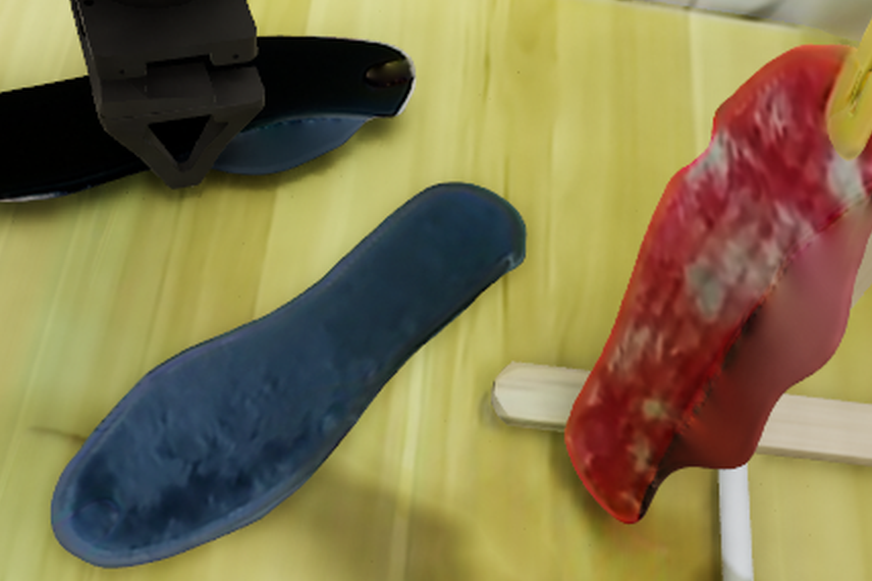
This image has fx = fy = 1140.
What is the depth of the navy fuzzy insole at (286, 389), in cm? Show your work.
Actual span ≈ 25.5 cm
Edge pixels: (57, 542), (526, 232)
Apparent span = sqrt((526 - 57)^2 + (542 - 232)^2) = 562 px
Depth = focal length * actual span / apparent span = 1140 * 25.5 / 562 = 51.7 cm
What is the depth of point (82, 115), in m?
0.536
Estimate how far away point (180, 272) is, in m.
0.533
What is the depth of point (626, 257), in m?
0.575
